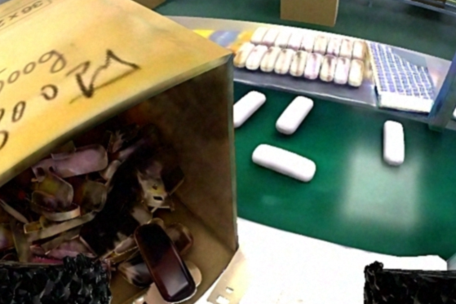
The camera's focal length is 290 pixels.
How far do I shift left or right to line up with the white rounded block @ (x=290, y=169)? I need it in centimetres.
right 6.7

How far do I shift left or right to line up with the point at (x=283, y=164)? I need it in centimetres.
right 5.7

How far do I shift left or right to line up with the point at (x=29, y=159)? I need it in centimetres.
left 8.4

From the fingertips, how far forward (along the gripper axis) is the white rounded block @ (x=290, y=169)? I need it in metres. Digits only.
0.338

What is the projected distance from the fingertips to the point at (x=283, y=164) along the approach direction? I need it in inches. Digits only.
13.5

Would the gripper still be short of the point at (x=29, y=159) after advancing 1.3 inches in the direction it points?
nope

